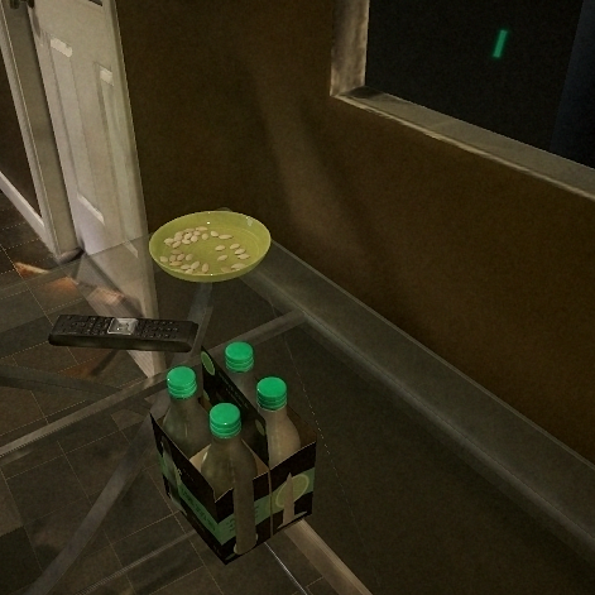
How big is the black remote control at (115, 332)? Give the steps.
True span ≈ 18.9 cm
Edges: (51, 329), (195, 337)
Span in the image = √((195 - 51)² + (337 - 329)²) = 144 px
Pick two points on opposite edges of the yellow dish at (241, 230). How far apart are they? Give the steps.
True span ≈ 18.4 cm
Edges: (149, 246), (268, 246)
Span in the image = 268 - 149 = 119 px
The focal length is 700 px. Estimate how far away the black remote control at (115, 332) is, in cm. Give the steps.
Distance = focal length × true span / span in the image = 700 × 18.9 / 144 = 91.9 cm
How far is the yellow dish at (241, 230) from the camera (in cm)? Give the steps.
Distance = focal length × true span / span in the image = 700 × 18.4 / 119 = 108.2 cm
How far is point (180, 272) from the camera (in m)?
1.005
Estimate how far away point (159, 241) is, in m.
1.104
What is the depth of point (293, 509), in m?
0.667
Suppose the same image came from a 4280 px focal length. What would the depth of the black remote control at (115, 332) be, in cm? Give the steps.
Distance = focal length × true span / span in the image = 4280 × 18.9 / 144 = 561.8 cm
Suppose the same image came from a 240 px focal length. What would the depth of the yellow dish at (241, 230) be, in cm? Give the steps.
Distance = focal length × true span / span in the image = 240 × 18.4 / 119 = 37.1 cm
